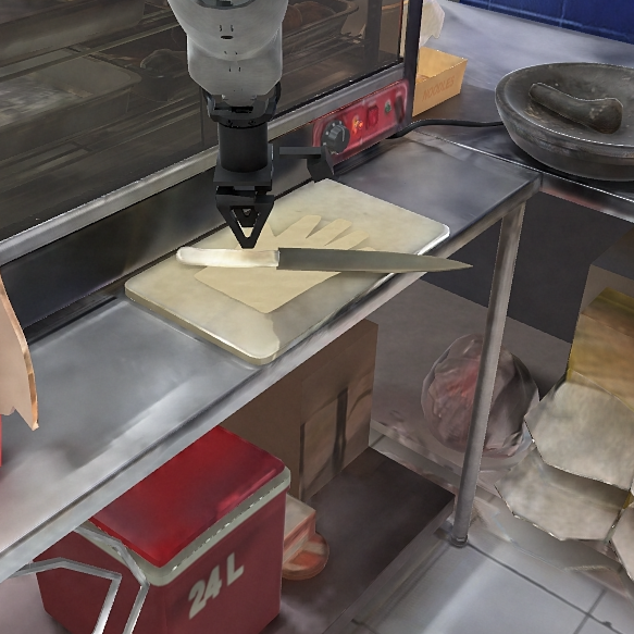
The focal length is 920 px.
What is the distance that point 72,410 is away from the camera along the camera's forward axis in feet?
3.12

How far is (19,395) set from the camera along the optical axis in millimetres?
813

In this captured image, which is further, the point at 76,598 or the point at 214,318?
the point at 76,598

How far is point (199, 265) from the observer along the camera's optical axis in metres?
1.16

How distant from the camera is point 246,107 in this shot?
1.05 meters

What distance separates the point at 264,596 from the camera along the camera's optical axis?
1.50 meters

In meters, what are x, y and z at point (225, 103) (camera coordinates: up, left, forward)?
(0.244, 0.105, 1.050)

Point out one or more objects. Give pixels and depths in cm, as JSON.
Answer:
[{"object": "black power cord", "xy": [412, 127], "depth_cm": 148.1}, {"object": "large white handled knife", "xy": [218, 256], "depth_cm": 114.9}, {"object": "cream cutting board", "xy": [189, 310], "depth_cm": 108.0}, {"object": "stone pestle", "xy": [598, 120], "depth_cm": 146.9}, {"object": "beige hand-shaped sheet", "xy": [256, 293], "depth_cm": 111.0}]

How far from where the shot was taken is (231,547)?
134.0cm

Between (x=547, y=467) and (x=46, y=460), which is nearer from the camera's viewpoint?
(x=46, y=460)

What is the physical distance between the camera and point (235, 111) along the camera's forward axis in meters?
1.05

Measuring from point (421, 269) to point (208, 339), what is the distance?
0.949 ft

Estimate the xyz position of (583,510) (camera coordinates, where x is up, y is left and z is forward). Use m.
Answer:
(-0.390, -0.537, 1.851)

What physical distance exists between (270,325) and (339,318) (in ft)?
0.31

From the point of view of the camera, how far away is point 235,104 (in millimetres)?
1011

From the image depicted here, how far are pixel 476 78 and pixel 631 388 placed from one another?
26.37 inches

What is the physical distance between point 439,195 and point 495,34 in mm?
795

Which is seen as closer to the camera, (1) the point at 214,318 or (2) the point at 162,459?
(2) the point at 162,459
